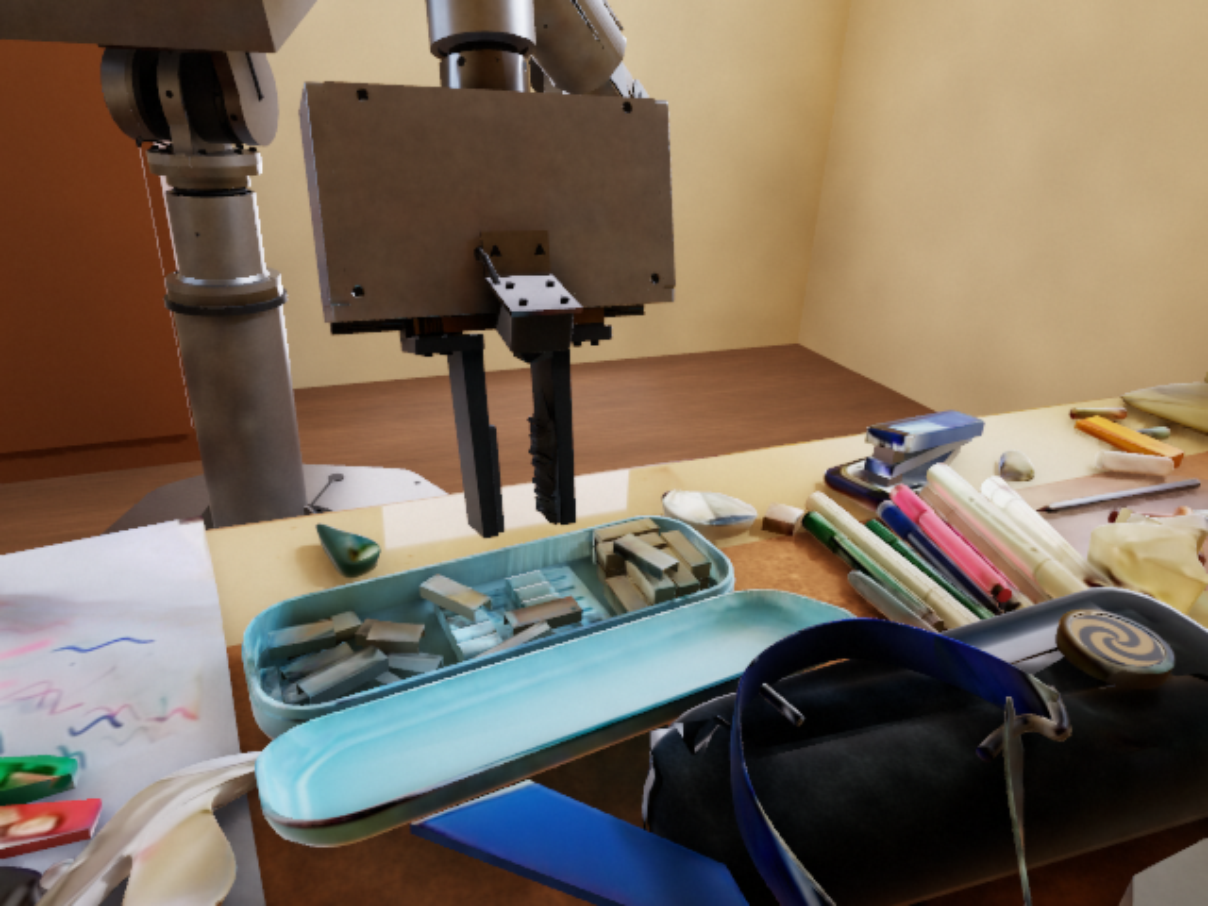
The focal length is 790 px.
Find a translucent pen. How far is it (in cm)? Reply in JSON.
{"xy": [882, 597], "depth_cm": 38.8}
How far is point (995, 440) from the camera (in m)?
0.60
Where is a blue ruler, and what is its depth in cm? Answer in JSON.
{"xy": [633, 874], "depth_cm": 20.0}
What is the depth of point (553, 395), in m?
0.33
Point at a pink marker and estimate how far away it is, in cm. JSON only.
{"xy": [925, 516], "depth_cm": 44.5}
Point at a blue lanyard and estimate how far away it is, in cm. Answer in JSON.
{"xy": [788, 654], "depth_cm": 25.6}
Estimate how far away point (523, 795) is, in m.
0.22
